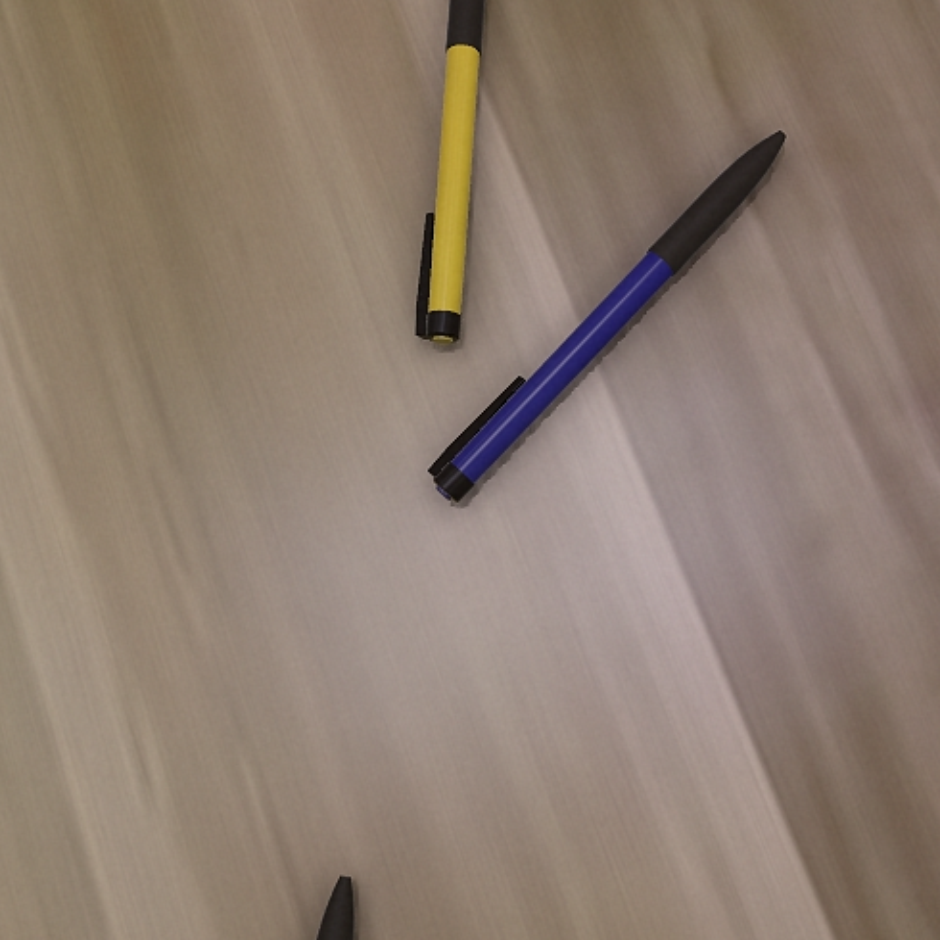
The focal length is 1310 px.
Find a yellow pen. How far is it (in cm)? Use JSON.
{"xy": [438, 236], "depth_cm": 38.1}
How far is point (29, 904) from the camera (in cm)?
34.9
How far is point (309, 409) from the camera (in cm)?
37.9
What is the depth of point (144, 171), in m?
0.398
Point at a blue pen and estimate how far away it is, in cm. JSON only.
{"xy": [647, 275], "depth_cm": 37.6}
